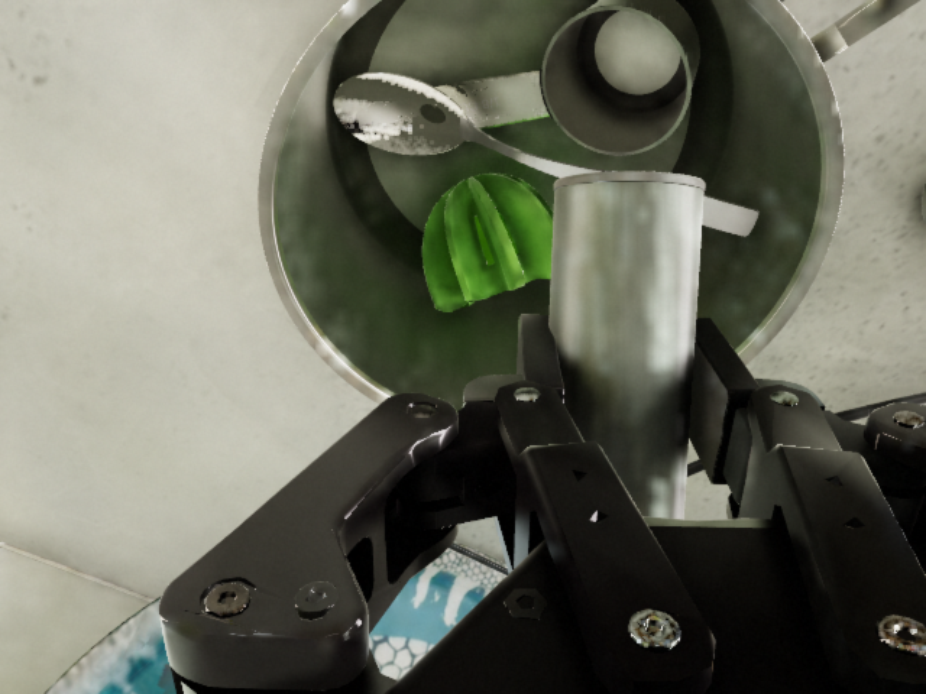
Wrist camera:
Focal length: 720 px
up-down alignment to the spoon seen at [363, 107], tool frame: 1.5 inches up
planar gripper move to the small metal measuring cup: 0.7 inches right / 1.6 inches up
the spoon seen at [363, 107] horizontal side vs hand: left
the spoon seen at [363, 107] camera depth: 11.1 inches
the small metal measuring cup ahead of fingertips along the approach axis: 5.5 inches
